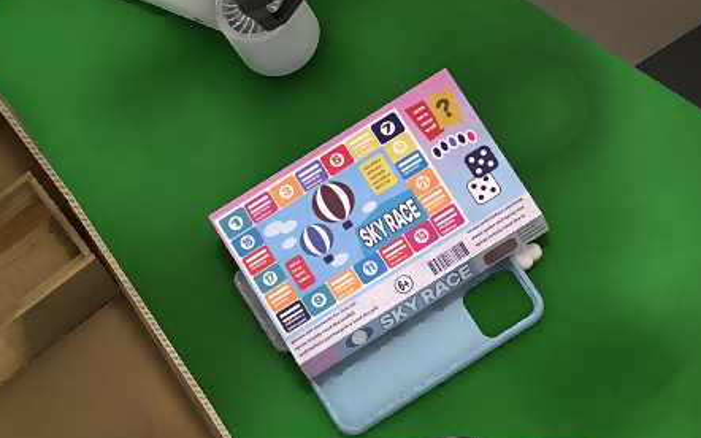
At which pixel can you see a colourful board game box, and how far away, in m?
[330, 272], 2.232 m

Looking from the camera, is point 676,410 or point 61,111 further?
point 61,111

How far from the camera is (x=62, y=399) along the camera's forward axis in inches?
89.97

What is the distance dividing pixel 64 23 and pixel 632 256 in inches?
16.65

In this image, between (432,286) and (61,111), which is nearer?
(432,286)

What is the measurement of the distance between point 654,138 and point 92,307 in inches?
14.70

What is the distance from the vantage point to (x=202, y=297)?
229.7 cm

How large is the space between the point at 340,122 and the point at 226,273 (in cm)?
12.3

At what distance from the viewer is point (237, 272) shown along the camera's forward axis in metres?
2.292

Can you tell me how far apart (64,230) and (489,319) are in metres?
0.280

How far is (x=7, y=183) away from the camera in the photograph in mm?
2349

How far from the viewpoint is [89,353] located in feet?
7.524

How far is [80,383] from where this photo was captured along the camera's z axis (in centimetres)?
228.7

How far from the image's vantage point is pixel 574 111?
2289 millimetres

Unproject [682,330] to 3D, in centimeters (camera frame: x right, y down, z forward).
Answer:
(20.6, 6.9, 222.1)

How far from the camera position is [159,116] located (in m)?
2.350

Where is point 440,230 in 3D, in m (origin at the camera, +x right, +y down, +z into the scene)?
(0.056, 0.007, 2.227)
